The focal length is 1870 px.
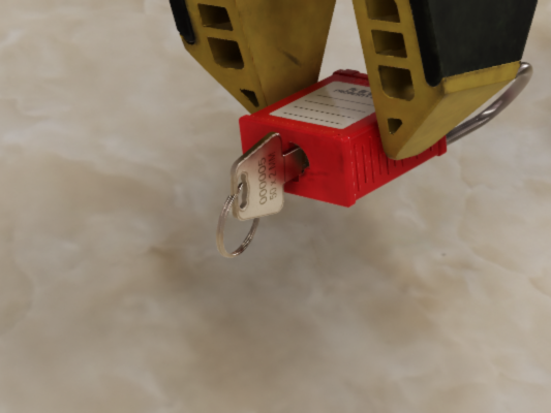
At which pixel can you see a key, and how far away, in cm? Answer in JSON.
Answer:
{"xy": [257, 198], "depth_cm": 50.6}

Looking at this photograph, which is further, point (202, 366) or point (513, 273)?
point (513, 273)

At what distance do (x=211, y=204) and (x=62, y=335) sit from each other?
0.083 meters

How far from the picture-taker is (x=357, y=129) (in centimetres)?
50.6

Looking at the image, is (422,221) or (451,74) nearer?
(451,74)

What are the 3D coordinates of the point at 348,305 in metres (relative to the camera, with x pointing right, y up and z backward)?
(0.024, -0.033, -0.618)

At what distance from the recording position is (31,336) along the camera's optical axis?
602 mm

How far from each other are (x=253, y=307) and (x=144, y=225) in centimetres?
5.6

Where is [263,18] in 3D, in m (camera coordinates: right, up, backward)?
(-0.003, 0.053, -0.526)

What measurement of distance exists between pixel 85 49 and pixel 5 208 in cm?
10.2

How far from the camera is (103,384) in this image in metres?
0.586

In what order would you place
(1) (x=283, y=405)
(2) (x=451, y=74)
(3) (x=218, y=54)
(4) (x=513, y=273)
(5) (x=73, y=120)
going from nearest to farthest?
(2) (x=451, y=74), (3) (x=218, y=54), (1) (x=283, y=405), (4) (x=513, y=273), (5) (x=73, y=120)

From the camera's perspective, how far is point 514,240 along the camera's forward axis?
2.123ft

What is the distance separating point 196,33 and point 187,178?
141 millimetres

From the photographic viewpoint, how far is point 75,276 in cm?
62.6

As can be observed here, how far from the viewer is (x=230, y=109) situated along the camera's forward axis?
2.306 feet

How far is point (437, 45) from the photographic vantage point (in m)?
0.475

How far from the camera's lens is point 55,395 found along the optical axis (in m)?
0.581
